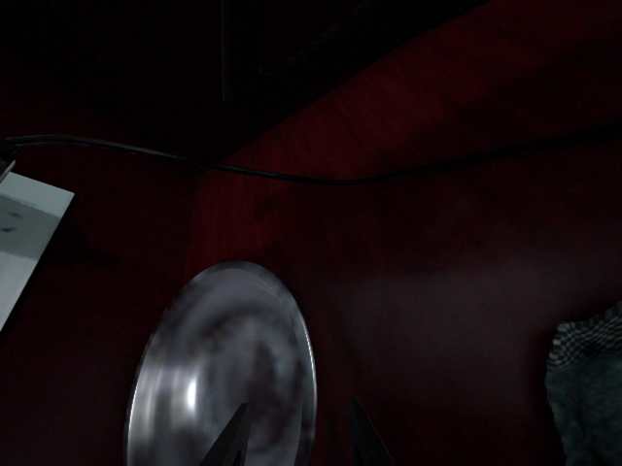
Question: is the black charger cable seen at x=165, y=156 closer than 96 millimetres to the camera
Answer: no

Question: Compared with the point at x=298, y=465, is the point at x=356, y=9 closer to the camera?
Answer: yes

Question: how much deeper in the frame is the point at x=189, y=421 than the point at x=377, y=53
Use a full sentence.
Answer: The point at x=189, y=421 is farther from the camera than the point at x=377, y=53 by 127 millimetres.

